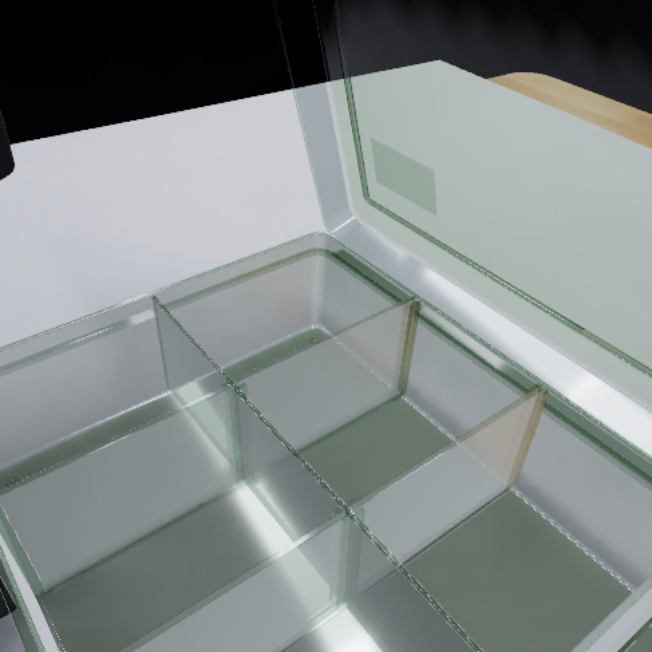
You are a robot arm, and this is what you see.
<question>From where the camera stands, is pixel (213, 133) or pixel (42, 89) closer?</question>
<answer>pixel (213, 133)</answer>
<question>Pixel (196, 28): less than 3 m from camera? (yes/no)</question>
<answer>yes</answer>
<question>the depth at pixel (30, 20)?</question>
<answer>1.11 m</answer>
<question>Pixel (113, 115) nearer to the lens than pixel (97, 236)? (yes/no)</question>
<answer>no</answer>
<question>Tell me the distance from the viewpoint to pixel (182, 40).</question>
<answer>1.23 m</answer>
